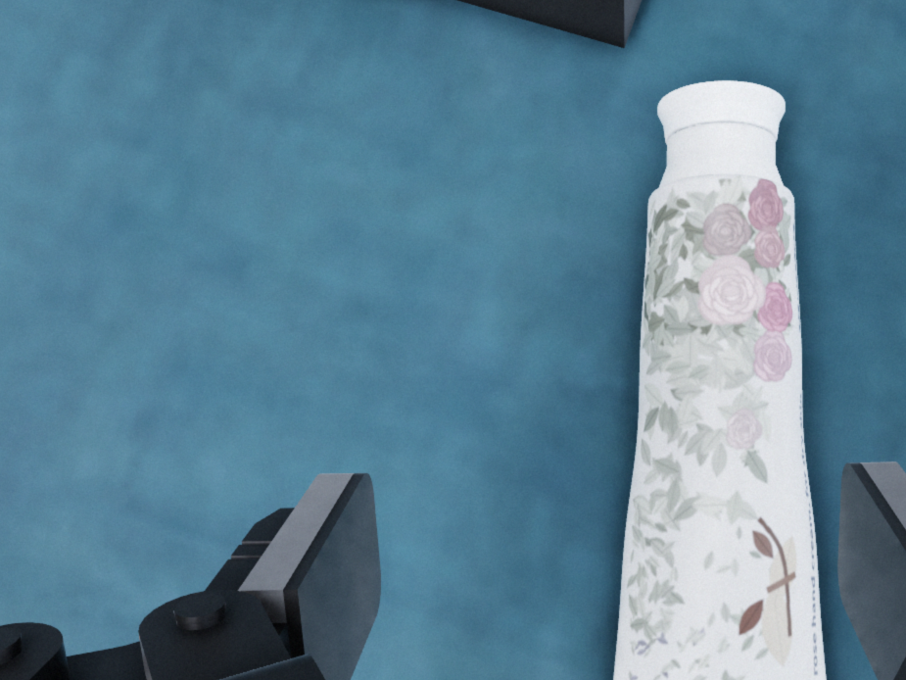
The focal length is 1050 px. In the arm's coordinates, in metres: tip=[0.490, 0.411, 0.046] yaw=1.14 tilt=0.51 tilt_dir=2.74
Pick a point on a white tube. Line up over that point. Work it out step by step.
White tube: pixel (701, 506)
Where the gripper would land: (614, 556)
Error right in the image ≈ 0.019 m
Error up in the image ≈ 0.010 m
Image right, in the arm's axes = (cos(yaw), sin(yaw)) = (cos(1.14), sin(1.14)) = (0.418, 0.909)
Image up, in the arm's axes = (-sin(yaw), cos(yaw)) = (-0.909, 0.418)
Move = error right × image right + error up × image up = 0.019 × (0.418, 0.909) + 0.010 × (-0.909, 0.418) = (-0.001, 0.021) m
Target = tip + move = (0.490, 0.411) + (-0.001, 0.021) = (0.489, 0.432) m
Distance to move = √((-0.001)² + 0.021²) = 0.021 m
Lined up already (within 0.02 m)? 0.021 ≥ 0.02, so no
